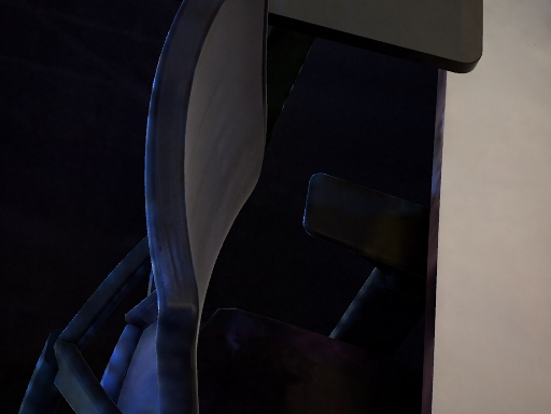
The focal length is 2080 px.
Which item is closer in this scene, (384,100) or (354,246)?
(354,246)

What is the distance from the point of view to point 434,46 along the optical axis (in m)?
1.923

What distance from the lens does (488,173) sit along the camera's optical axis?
205.0cm

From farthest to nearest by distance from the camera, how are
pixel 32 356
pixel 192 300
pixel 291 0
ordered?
pixel 32 356 → pixel 291 0 → pixel 192 300

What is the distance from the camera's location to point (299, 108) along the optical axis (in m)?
3.069

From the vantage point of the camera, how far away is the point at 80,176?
9.423ft

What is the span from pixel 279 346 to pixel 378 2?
442 mm

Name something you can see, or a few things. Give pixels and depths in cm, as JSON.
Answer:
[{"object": "chair", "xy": [385, 231], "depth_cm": 213.6}]

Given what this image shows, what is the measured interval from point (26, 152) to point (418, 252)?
2.929 ft

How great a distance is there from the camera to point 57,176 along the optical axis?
9.385ft

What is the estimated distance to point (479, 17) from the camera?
6.442ft

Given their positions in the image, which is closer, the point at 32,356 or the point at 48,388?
the point at 48,388

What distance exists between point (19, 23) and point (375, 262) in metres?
1.017

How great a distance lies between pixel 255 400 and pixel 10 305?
0.653 meters

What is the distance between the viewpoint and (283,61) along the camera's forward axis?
233.4 cm

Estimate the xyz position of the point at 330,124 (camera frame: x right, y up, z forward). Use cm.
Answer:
(8.2, 12.2, 306.8)

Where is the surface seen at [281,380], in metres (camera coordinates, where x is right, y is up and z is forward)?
(0.006, -0.181, 2.176)

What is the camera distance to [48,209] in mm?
2821
